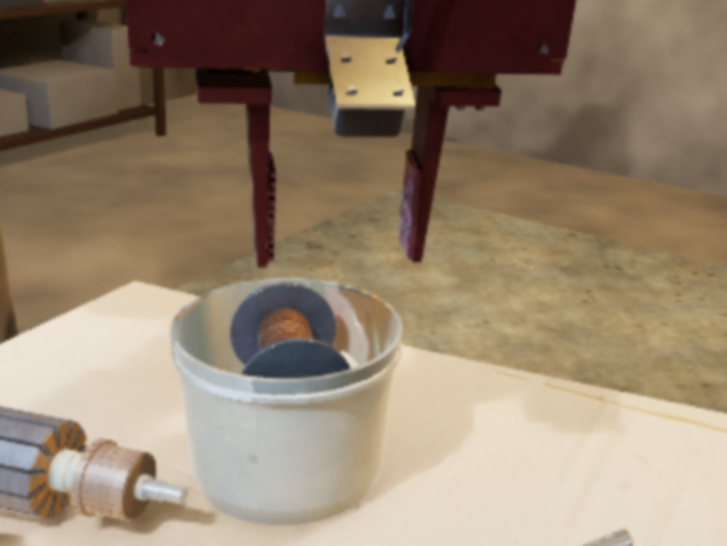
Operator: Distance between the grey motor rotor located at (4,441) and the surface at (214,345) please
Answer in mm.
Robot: 112
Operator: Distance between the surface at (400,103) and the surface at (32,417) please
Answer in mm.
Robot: 249
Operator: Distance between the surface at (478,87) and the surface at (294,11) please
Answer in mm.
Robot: 78
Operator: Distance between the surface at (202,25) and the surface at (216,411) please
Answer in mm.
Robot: 183
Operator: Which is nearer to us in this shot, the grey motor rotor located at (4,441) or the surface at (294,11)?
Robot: surface at (294,11)
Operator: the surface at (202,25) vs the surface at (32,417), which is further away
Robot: surface at (32,417)
